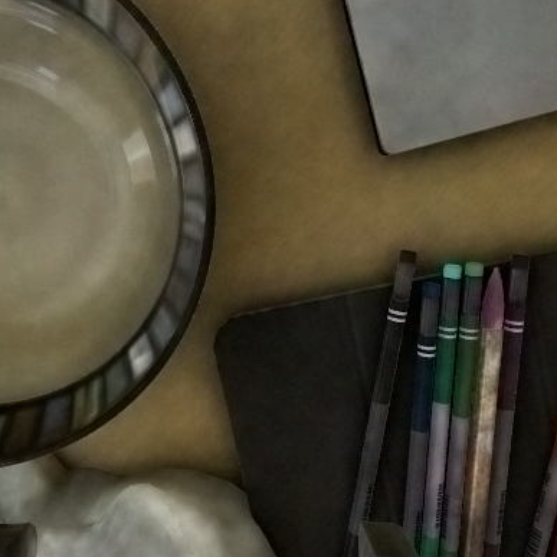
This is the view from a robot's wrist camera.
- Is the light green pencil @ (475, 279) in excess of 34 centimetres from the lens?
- No.
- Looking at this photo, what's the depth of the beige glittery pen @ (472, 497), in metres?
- 0.260 metres.
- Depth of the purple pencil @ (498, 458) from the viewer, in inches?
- 10.2 inches.
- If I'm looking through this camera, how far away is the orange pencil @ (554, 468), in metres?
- 0.261 metres.
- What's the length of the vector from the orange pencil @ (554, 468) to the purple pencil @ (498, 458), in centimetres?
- 2.5 centimetres.
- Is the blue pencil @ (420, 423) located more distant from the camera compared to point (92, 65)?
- Yes.
